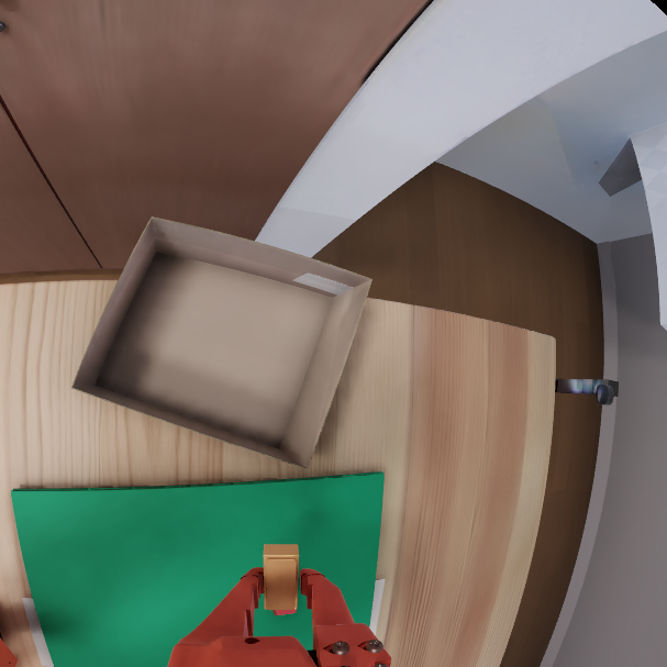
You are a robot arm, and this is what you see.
the beige toy brick at [280, 575] compared to the open box at [269, 382], nearer	the beige toy brick
spatial distance the surface at [191, 59] to the surface at [234, 609]	0.37 meters
range to the surface at [295, 326]	0.25 meters
distance from camera to the surface at [4, 606]	0.15 meters
the open box at [269, 382] to the beige toy brick at [280, 575] dist	0.12 meters
3D dist the surface at [423, 451] to the surface at [582, 343]	1.70 meters
nearer of the surface at [582, 343] and the surface at [423, 451]	the surface at [423, 451]
